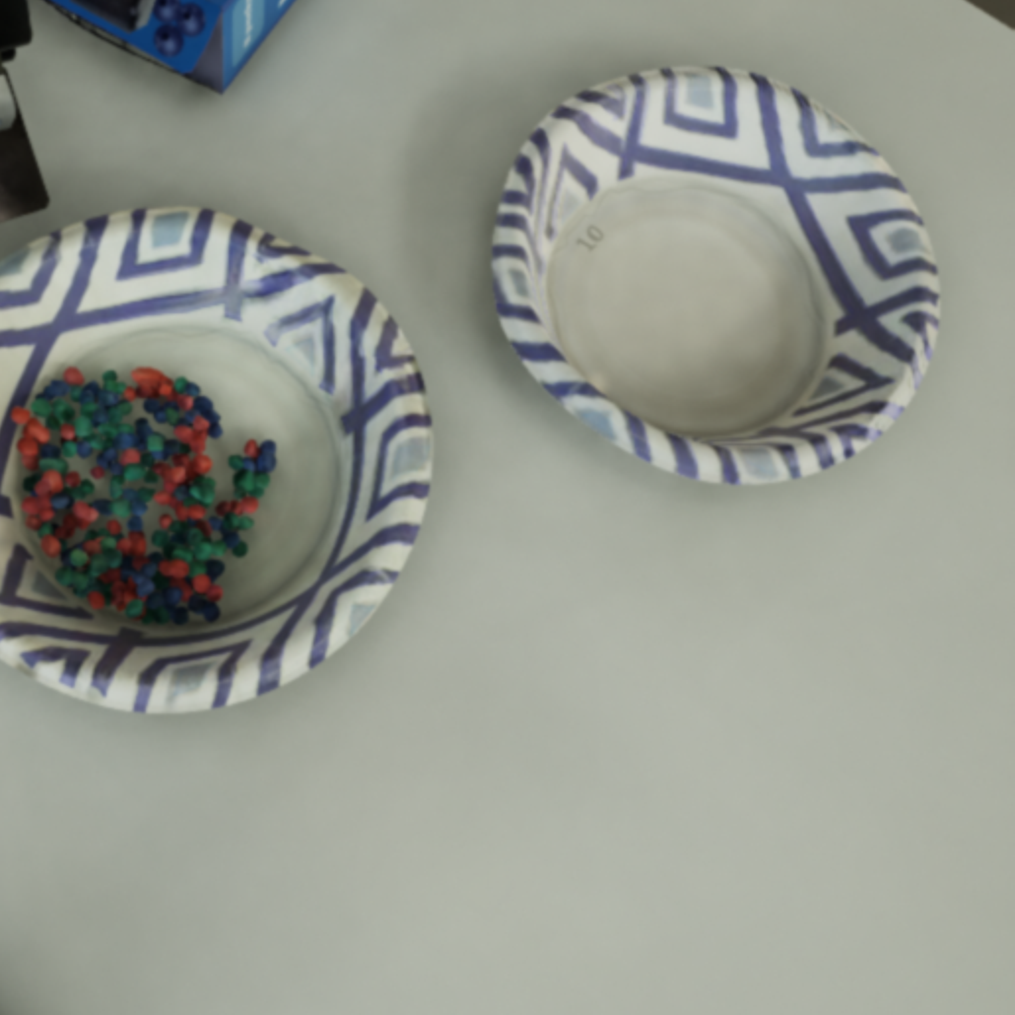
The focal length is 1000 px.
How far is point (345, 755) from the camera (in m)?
0.297
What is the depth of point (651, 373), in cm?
34.6
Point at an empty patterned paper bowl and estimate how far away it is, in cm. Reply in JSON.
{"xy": [645, 235], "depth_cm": 36.2}
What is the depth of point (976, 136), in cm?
39.7
